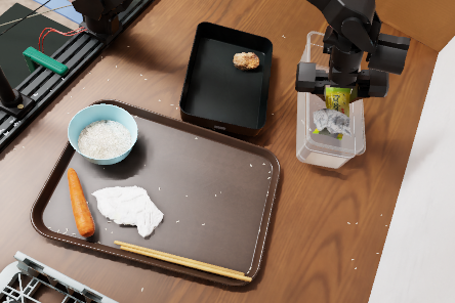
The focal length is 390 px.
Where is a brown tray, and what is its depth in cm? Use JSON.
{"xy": [189, 177], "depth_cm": 78.4}
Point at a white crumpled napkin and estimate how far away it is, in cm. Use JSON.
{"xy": [138, 208], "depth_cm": 71.5}
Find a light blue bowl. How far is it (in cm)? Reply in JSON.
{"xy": [109, 115], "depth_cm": 77.0}
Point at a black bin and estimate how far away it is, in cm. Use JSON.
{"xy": [209, 80], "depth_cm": 90.5}
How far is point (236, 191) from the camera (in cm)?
79.9
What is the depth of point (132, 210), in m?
0.711
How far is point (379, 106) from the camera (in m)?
1.028
